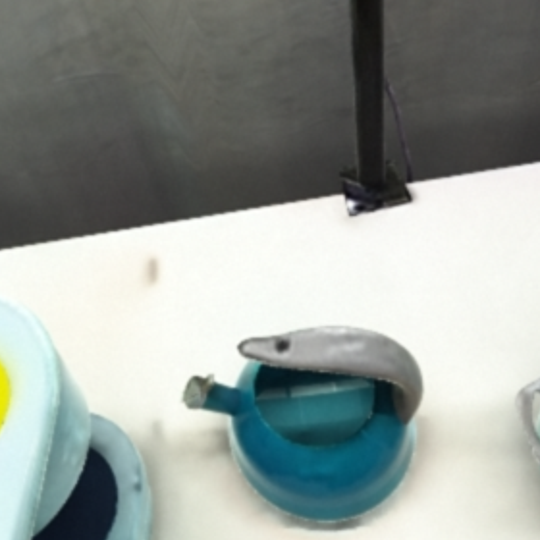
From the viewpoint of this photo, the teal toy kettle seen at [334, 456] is 380 mm away.
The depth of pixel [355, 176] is 585 mm.
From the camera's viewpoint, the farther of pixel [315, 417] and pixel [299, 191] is pixel [299, 191].
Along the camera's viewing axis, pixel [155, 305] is 536 mm out.
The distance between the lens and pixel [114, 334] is 523 mm.
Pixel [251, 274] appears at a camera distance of 543 mm.
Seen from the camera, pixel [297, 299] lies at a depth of 523 mm.
